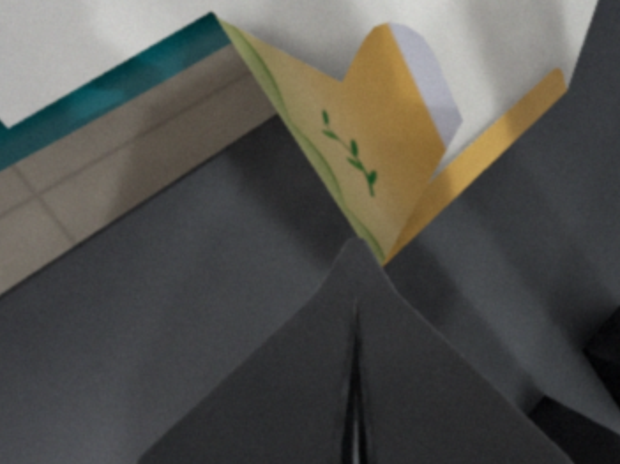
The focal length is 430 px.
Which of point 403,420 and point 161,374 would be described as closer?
point 403,420

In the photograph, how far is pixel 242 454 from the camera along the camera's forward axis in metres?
0.046

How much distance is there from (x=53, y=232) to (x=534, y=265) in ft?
1.415

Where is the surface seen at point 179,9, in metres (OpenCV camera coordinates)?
(-0.038, -0.068, 0.127)

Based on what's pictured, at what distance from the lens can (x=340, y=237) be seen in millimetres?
257

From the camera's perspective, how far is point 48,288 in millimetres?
226

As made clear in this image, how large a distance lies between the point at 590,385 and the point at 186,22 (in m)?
0.352

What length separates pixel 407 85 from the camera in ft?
0.358

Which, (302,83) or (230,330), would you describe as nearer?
(302,83)

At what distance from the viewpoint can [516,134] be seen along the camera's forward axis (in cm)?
19.7

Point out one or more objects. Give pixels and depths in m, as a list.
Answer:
- partly folded box (359, 36): 0.150 m

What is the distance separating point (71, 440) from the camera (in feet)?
0.763

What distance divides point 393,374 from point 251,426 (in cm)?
1.8

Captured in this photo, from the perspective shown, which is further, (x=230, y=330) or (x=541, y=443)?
(x=230, y=330)

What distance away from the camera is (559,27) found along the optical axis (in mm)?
188

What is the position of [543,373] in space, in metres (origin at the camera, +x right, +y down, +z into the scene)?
(0.168, 0.097, 0.296)

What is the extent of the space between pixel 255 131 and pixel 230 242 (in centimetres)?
6.4

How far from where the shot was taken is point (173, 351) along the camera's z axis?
0.789 feet
